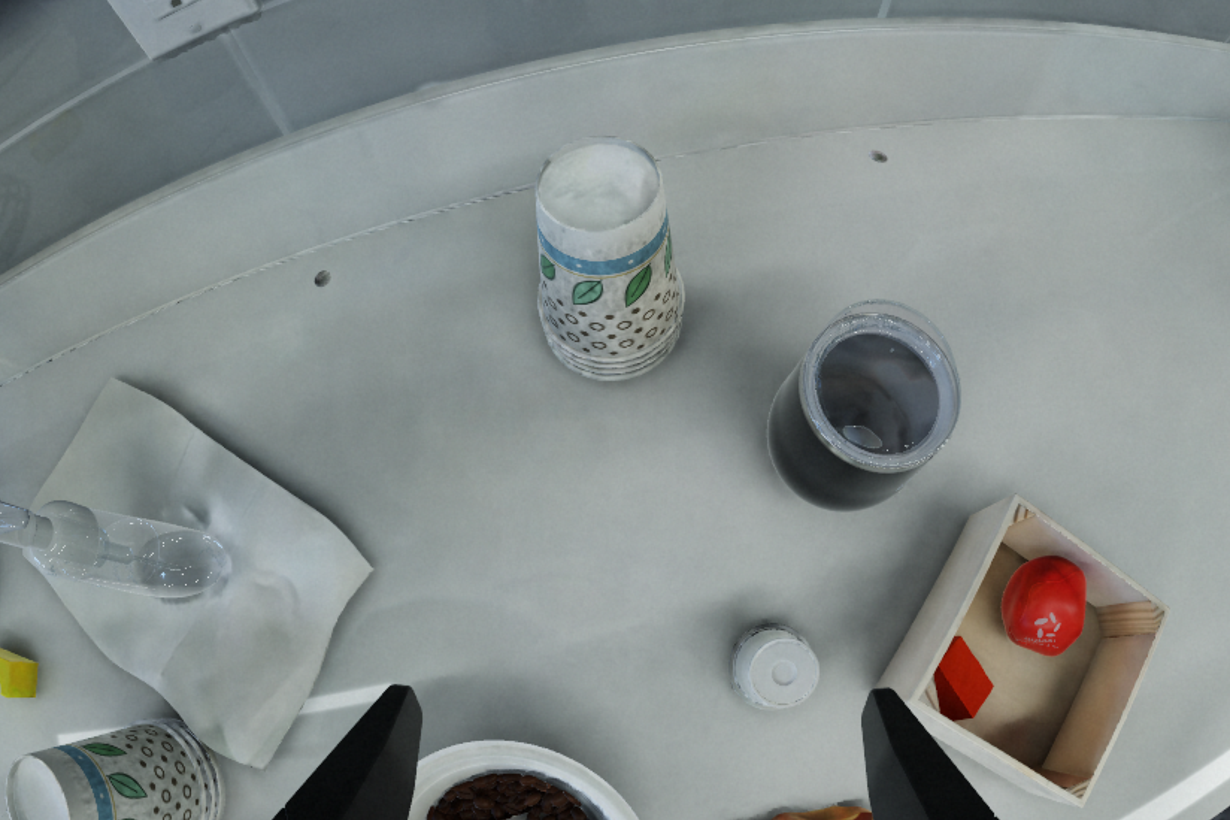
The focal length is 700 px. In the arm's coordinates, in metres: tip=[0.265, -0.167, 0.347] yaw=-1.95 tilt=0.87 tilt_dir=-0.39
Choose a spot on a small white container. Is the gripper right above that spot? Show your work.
Small white container: at (760, 677)
Spot straight below the gripper: (649, 667)
Gap right in the image ≈ 0.058 m
Gap up in the image ≈ -0.004 m
Image right, in the arm's axes = (cos(yaw), sin(yaw)) = (cos(-1.95), sin(-1.95)) = (-0.370, -0.929)
Image up, in the arm's axes = (-sin(yaw), cos(yaw)) = (0.929, -0.370)
Move = gap right × image right + gap up × image up = 0.058 × (-0.370, -0.929) + (-0.004) × (0.929, -0.370) = (-0.025, -0.052) m
Target = tip + move = (0.265, -0.167) + (-0.025, -0.052) = (0.240, -0.219) m
Length of the move = √((-0.025)² + (-0.052)²) = 0.058 m
Lined up (within 0.02 m)? 0.058 ≥ 0.02, so no
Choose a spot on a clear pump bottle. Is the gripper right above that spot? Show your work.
Clear pump bottle: at (178, 572)
Spot straight below the gripper: (649, 667)
Gap right in the image ≈ -0.291 m
Gap up in the image ≈ 0.038 m
Image right, in the arm's axes = (cos(yaw), sin(yaw)) = (cos(-1.95), sin(-1.95)) = (-0.370, -0.929)
Image up, in the arm's axes = (-sin(yaw), cos(yaw)) = (0.929, -0.370)
Move = gap right × image right + gap up × image up = -0.291 × (-0.370, -0.929) + 0.038 × (0.929, -0.370) = (0.143, 0.256) m
Target = tip + move = (0.265, -0.167) + (0.143, 0.256) = (0.408, 0.089) m
Length of the move = √(0.143² + 0.256²) = 0.293 m
Lined up (within 0.02 m)? 0.293 ≥ 0.02, so no
